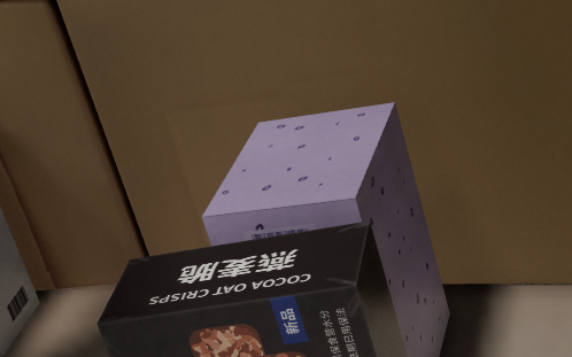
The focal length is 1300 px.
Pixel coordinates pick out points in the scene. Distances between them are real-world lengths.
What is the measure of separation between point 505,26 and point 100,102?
0.286 meters

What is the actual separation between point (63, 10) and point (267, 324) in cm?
34.6

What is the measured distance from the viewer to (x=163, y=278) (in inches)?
23.73

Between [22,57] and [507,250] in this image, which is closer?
[507,250]

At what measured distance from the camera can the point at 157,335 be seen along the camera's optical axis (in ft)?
1.898

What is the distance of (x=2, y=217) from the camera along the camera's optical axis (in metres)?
0.917

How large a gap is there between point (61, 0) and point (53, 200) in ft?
0.525

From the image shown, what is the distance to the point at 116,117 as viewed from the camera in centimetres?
86.2

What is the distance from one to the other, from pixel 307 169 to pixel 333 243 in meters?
0.102

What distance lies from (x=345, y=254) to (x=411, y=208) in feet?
0.549

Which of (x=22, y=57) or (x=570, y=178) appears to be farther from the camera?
(x=22, y=57)

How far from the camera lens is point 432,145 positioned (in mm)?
773

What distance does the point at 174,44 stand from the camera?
81.2 centimetres

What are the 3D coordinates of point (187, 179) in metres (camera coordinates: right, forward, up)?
(-0.065, 0.864, -0.001)

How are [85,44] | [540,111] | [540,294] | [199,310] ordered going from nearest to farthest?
[199,310] < [540,111] < [540,294] < [85,44]

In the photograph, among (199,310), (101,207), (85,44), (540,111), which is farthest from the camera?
(101,207)

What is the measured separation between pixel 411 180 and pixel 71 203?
28.4 centimetres

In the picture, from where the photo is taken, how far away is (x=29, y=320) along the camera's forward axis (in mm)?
932

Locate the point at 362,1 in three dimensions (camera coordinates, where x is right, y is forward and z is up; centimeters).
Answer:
(4.4, 74.3, 10.1)

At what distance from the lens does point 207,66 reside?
810 mm

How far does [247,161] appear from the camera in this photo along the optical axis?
0.714 metres

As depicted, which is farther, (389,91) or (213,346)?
(389,91)

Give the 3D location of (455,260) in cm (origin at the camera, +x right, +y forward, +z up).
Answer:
(10.5, 80.8, -5.1)
